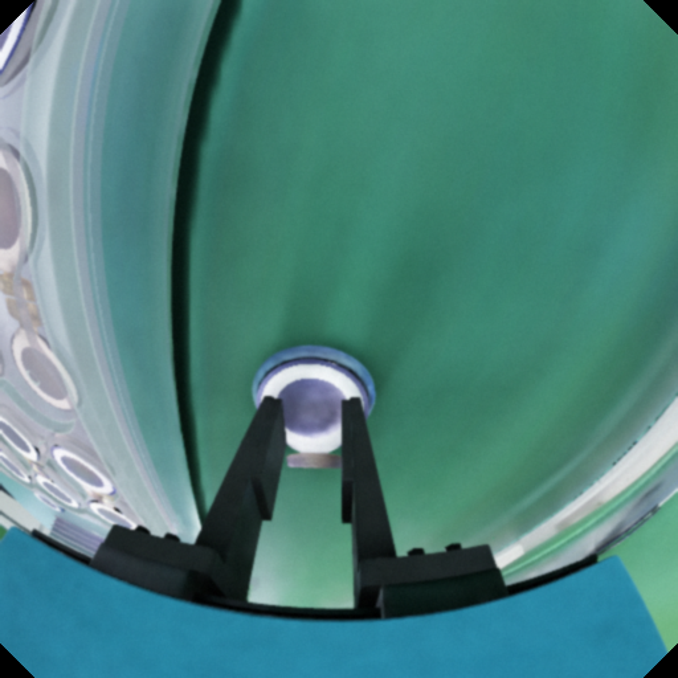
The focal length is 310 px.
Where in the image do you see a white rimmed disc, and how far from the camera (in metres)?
(306, 393), 0.115 metres

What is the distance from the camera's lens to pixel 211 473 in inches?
6.58

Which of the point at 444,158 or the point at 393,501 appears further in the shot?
the point at 393,501

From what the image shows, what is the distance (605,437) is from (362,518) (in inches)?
8.35

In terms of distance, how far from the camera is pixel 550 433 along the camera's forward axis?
0.150 m

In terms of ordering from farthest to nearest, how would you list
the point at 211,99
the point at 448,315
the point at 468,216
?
the point at 448,315, the point at 468,216, the point at 211,99

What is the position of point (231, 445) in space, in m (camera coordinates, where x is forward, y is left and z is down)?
(0.149, 0.056, 0.055)

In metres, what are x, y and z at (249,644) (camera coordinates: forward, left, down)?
(0.029, 0.013, 0.045)

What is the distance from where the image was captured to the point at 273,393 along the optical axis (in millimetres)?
115

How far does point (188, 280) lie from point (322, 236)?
0.048 meters

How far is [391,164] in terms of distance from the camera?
0.257 ft

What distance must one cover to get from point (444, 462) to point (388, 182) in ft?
0.475

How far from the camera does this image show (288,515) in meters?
0.198

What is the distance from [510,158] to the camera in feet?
0.244

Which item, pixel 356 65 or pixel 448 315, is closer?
pixel 356 65

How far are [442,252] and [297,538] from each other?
0.807 ft

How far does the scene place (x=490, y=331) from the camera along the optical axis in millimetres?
110

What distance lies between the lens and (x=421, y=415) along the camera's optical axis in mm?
135
